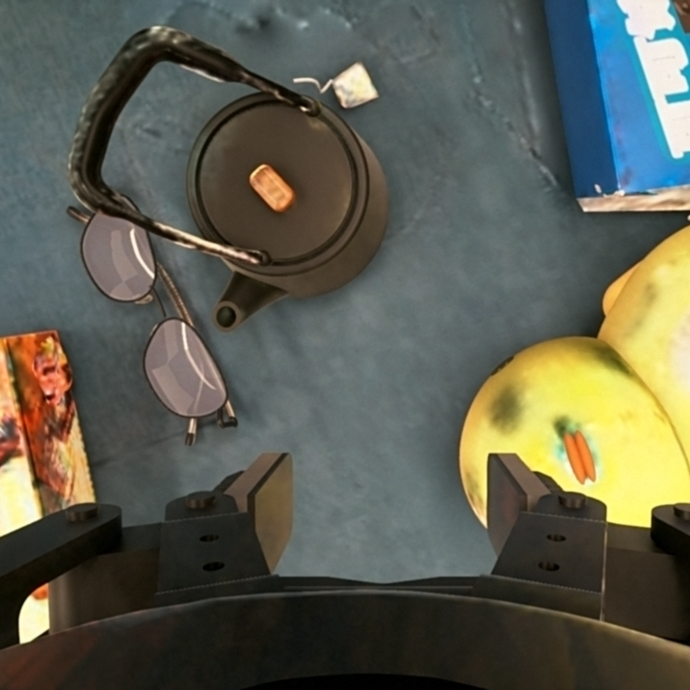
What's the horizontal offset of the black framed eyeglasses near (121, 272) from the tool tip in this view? 0.136 metres to the left.
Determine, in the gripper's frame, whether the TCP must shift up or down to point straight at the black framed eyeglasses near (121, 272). Up.
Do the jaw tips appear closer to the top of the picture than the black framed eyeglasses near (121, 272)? No.
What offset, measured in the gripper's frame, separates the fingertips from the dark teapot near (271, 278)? 0.054 metres to the left; 0.060 metres up; 0.115 metres forward.
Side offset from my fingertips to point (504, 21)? 0.057 metres to the right.
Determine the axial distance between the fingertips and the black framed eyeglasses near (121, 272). Approximately 0.148 metres.
